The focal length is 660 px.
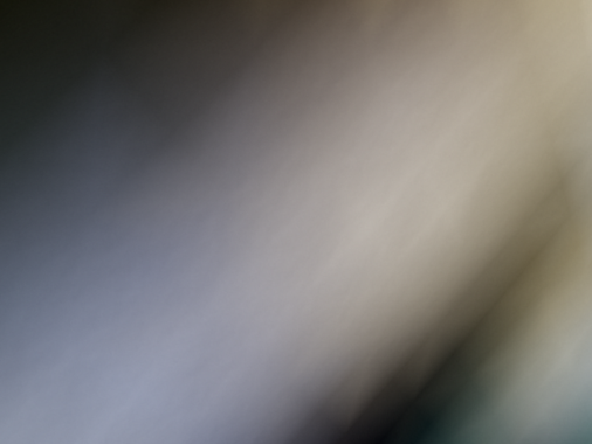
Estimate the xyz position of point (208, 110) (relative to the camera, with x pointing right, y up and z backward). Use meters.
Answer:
(-0.016, 0.020, -0.117)

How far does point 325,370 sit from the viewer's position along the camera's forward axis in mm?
174

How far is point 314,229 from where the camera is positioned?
0.485 ft

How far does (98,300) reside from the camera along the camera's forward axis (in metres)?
0.120

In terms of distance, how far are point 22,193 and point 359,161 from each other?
0.240ft

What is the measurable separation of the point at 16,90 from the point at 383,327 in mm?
118

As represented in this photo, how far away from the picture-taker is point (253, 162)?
129 mm

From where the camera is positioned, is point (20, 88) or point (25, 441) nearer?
point (20, 88)

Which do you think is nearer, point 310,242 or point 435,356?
point 310,242

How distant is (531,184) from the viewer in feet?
0.652

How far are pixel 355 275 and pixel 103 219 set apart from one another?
0.233 ft

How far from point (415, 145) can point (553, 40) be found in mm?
52

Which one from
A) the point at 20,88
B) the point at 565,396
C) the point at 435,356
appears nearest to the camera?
the point at 20,88

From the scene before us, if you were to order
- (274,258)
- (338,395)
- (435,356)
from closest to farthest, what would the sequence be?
(274,258) → (338,395) → (435,356)

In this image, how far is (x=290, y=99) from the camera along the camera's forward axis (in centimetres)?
12.8

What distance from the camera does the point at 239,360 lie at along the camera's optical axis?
0.151 metres

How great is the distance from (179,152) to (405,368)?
0.369ft

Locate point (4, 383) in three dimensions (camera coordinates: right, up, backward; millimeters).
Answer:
(-51, -28, -115)

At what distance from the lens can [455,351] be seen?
21.4 centimetres

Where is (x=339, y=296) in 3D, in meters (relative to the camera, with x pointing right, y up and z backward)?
(0.011, -0.018, -0.164)

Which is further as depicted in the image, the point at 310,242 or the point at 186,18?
the point at 310,242

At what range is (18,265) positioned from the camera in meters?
0.107
